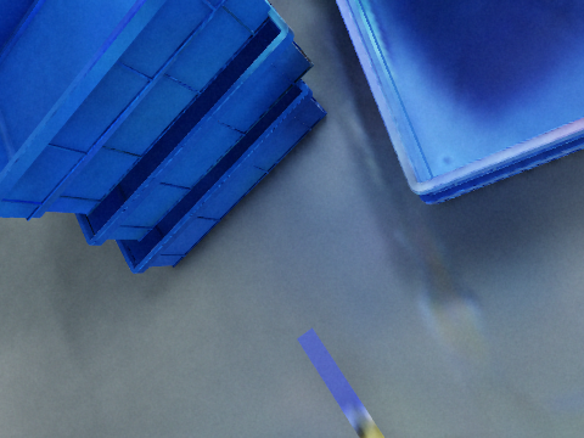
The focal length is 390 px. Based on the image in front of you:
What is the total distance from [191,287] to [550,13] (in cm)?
95.1

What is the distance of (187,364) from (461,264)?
72.8 centimetres

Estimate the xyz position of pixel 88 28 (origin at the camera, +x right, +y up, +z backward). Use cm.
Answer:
(-38.4, 35.8, -72.9)

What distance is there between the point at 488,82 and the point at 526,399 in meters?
0.556

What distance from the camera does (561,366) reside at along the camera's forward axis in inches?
27.15

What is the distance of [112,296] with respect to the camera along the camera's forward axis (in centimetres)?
119.2

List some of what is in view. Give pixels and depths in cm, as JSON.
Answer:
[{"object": "blue crate", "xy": [497, 174], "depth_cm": 64.0}]

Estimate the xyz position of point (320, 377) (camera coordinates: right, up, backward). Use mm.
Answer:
(63, -353, -877)

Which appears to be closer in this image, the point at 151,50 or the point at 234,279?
the point at 151,50

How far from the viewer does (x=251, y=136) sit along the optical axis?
3.319ft

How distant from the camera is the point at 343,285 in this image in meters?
0.872

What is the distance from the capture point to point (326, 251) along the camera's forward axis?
0.897 meters

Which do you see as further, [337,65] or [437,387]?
[337,65]

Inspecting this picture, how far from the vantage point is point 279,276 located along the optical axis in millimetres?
945

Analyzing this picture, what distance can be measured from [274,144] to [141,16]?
16.43 inches

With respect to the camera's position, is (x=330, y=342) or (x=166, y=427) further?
(x=166, y=427)

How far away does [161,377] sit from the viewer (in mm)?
1078

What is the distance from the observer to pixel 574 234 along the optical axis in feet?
2.290
